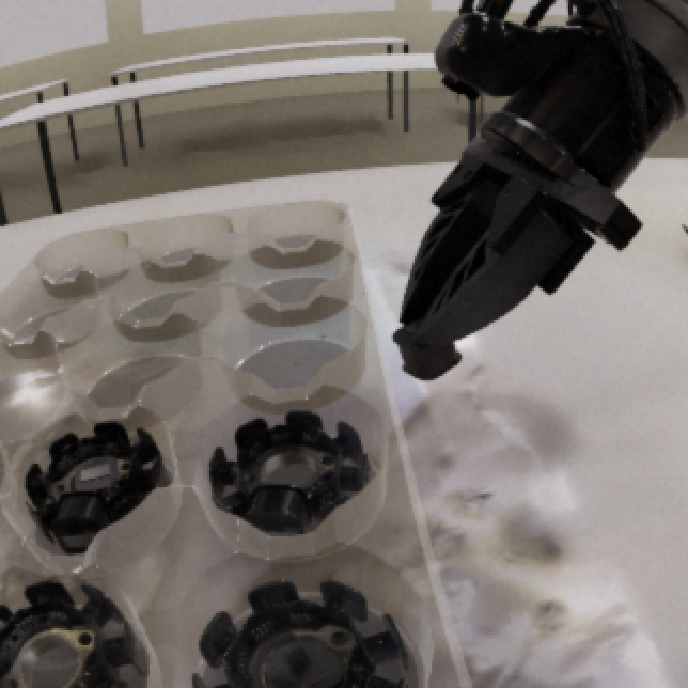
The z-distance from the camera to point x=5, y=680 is 20.5 cm.
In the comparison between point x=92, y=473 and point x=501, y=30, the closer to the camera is point x=501, y=30.
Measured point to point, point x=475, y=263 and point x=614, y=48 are 11.6 cm apart.
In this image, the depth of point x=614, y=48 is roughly 22.0 cm.
